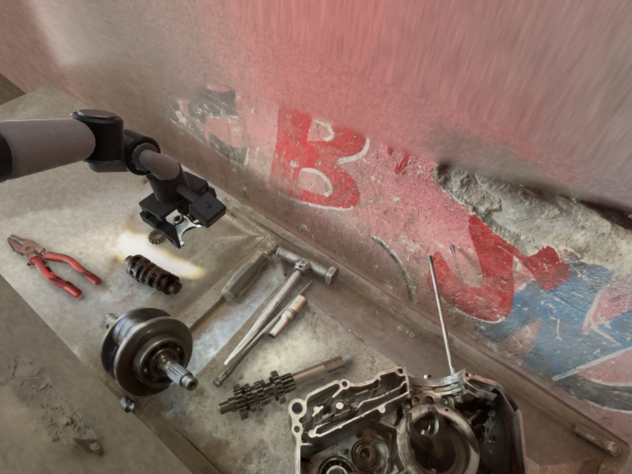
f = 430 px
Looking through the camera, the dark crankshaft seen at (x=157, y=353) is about 23.4 inches away.
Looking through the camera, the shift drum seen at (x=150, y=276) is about 29.0 inches away.
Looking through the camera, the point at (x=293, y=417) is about 20.6 inches away.
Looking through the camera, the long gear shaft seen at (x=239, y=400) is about 23.4 inches away.
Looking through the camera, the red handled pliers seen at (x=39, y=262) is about 30.8 inches away.
